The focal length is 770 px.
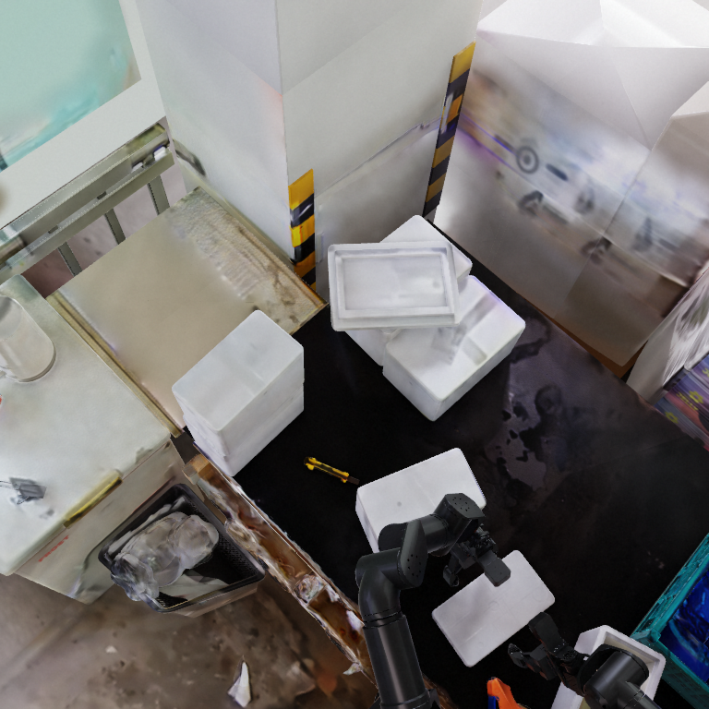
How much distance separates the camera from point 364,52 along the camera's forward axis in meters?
1.870

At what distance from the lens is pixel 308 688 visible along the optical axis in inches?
103.49

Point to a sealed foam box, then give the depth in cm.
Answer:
[258, 371], 179.1 cm

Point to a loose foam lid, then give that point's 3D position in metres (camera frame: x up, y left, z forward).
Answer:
(366,298), at (0.148, -0.031, 2.051)

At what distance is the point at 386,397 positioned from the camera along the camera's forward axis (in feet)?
7.215

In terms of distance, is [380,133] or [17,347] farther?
[380,133]

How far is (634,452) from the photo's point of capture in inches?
84.89

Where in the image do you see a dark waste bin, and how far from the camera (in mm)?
(168,578), 2327 mm

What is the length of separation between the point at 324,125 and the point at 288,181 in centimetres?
17.3

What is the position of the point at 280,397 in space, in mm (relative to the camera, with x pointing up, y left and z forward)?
(-107, 185, 1921)

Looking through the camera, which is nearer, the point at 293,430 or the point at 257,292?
the point at 293,430

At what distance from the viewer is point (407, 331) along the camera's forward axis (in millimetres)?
2087

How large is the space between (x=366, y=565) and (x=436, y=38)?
141.0 centimetres

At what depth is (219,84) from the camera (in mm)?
1942

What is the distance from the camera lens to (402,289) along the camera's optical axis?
2067 mm

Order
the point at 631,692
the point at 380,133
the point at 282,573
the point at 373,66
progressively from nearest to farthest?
the point at 631,692
the point at 373,66
the point at 282,573
the point at 380,133

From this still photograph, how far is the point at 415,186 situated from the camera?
8.909 ft

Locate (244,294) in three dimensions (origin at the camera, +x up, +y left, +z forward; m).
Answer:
(0.182, 0.332, 2.327)

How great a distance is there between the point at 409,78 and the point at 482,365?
815 millimetres

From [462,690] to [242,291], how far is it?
1256 millimetres
